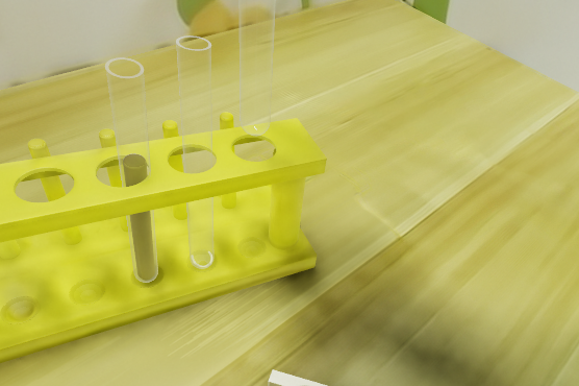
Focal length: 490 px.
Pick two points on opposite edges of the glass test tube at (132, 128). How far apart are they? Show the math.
Actual size: about 5.5 cm
Edges: (123, 57), (140, 183)
Apparent size = sqrt((140 - 123)^2 + (183 - 57)^2) = 127 px
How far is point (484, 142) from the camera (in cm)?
46.3
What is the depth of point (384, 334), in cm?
30.0
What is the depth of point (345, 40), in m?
0.556
